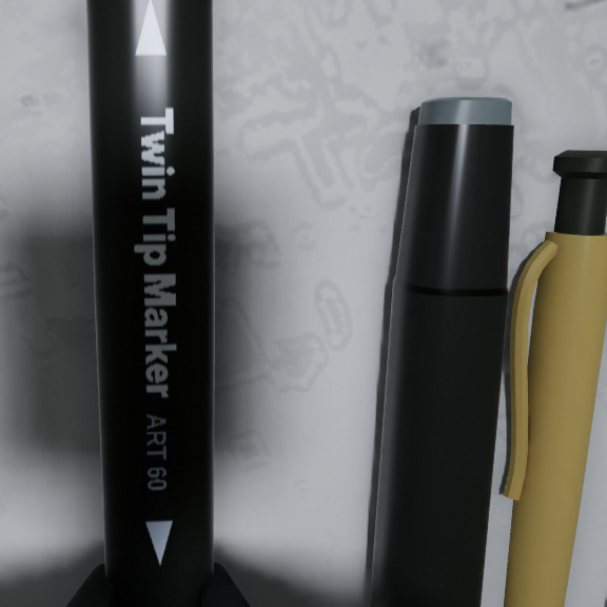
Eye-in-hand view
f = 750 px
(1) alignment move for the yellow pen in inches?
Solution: 2.4 inches right and 1.3 inches up, roughly.
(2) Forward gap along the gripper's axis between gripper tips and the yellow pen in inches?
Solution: Roughly 0.5 inches ahead of the tips.
